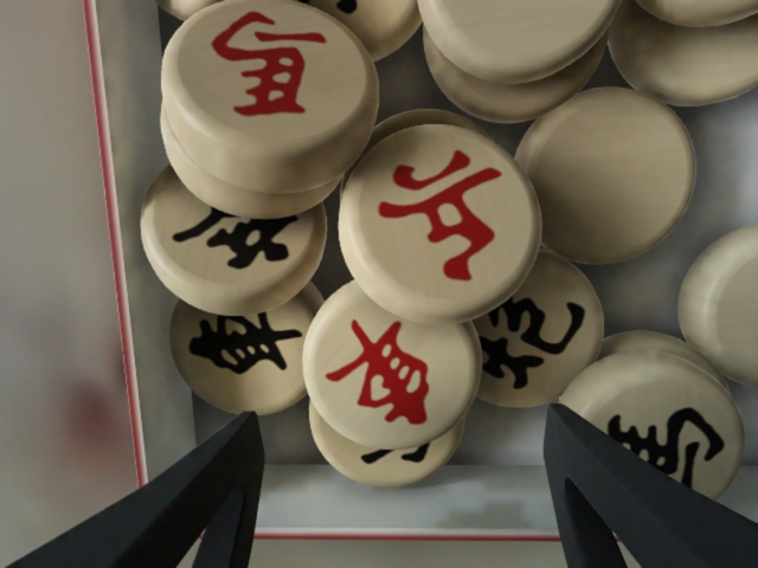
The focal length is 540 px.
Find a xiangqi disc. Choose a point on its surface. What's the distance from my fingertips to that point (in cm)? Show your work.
Where the fingertips would meet: at (401, 429), depth ~ 11.6 cm
Xiangqi disc: at (617, 166), depth ~ 13.7 cm
Forward = object depth - fingertip depth = 13.7 - 11.6 = 2.1 cm
Right of the fingertips ~ 5.6 cm
Down from the fingertips ~ -6.1 cm
Total distance = sqrt(forward**2 + right**2 + down**2) = sqrt(2.1**2 + 5.6**2 + (-6.1)**2) = 8.5 cm
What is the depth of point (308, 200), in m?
0.13
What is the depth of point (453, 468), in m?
0.17
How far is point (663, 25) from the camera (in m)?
0.13
